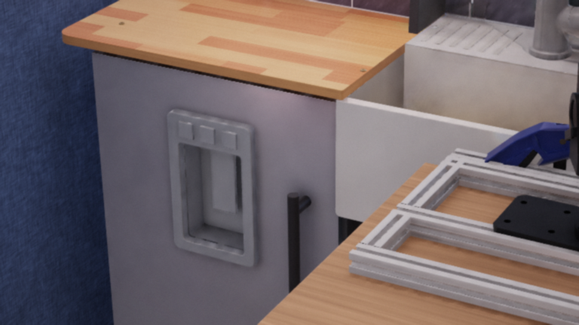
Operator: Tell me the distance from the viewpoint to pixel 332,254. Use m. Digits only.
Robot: 1.23
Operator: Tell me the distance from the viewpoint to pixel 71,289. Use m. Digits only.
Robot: 1.93
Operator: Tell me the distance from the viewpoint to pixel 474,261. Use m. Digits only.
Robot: 1.22
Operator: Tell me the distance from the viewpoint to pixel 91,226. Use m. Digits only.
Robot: 1.94
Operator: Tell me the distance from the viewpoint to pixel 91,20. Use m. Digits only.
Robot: 1.77
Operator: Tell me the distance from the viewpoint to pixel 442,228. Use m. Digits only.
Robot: 1.24
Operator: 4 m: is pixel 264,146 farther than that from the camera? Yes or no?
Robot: no
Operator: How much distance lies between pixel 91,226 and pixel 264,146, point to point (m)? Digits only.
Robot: 0.40
